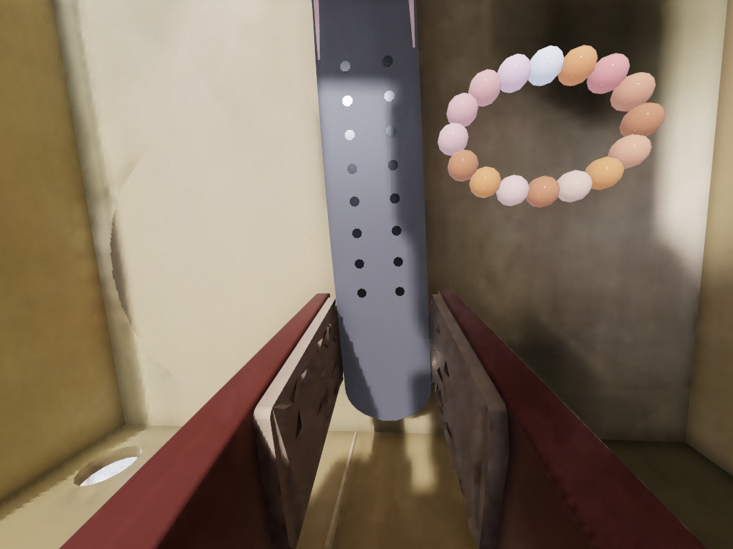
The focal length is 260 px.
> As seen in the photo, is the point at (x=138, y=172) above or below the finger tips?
above
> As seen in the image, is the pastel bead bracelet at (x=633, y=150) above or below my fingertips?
above
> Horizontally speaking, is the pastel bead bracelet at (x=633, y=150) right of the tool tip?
yes
